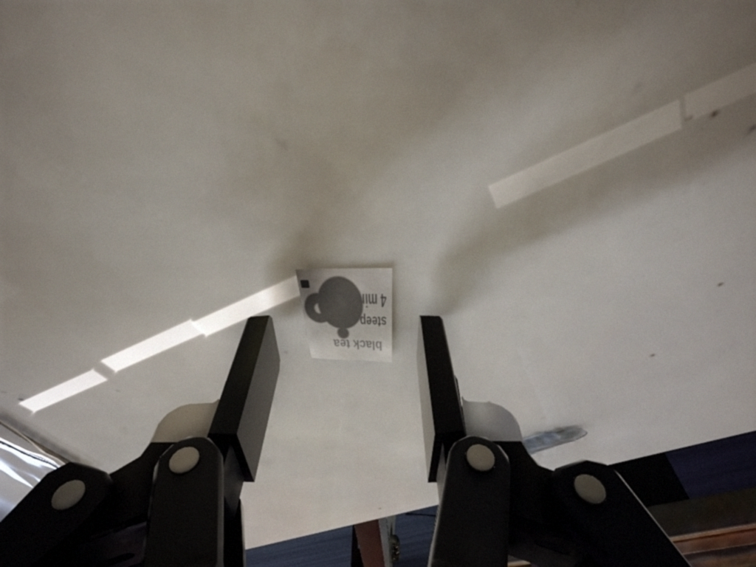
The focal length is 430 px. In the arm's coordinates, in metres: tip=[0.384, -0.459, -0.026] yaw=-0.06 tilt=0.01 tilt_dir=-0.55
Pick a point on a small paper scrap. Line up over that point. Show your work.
Small paper scrap: pixel (338, 308)
Going straight down, the gripper lands at: (349, 319)
Error right in the picture: about -0.003 m
Error up in the picture: about 0.004 m
Picture right, in the arm's axes = (cos(yaw), sin(yaw)) = (cos(-0.06), sin(-0.06)) = (0.998, -0.060)
Picture up, in the arm's axes = (-sin(yaw), cos(yaw)) = (0.060, 0.998)
Move = error right * picture right + error up * picture up = -0.003 * (0.998, -0.060) + 0.004 * (0.060, 0.998) = (-0.003, 0.004) m
Goal = tip + move = (0.384, -0.459) + (-0.003, 0.004) = (0.381, -0.455) m
Distance to move = sqrt((-0.003)^2 + 0.004^2) = 0.005 m
Lined up before the move (within 0.02 m)? 0.005 < 0.02, so yes
